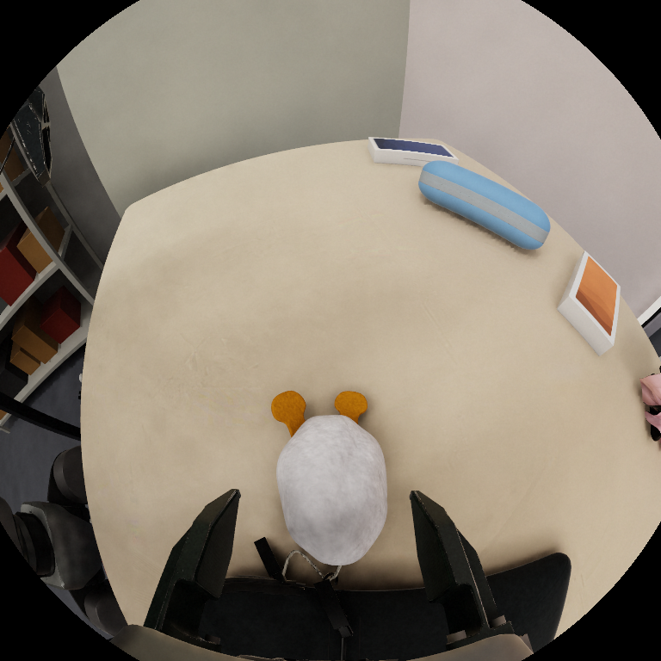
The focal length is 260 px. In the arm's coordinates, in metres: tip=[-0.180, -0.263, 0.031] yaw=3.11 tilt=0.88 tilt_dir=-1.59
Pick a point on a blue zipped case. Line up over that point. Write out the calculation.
Blue zipped case: at (490, 203)
Going straight down, the gripper lands at: (325, 496)
Gap right in the image ≈ 0.205 m
Gap up in the image ≈ 0.288 m
Image right, in the arm's axes = (cos(yaw), sin(yaw)) = (cos(3.11), sin(3.11)) = (-1.000, 0.032)
Image up, in the arm's axes = (-sin(yaw), cos(yaw)) = (-0.032, -1.000)
Move = gap right * image right + gap up * image up = 0.205 * (-1.000, 0.032) + 0.288 * (-0.032, -1.000) = (-0.214, -0.281) m
New position = tip + move = (-0.180, -0.263) + (-0.214, -0.281) = (-0.394, -0.544) m
Distance to move = sqrt((-0.214)^2 + (-0.281)^2) = 0.353 m
Already lined up (within 0.02 m)? 0.353 >= 0.02, so no
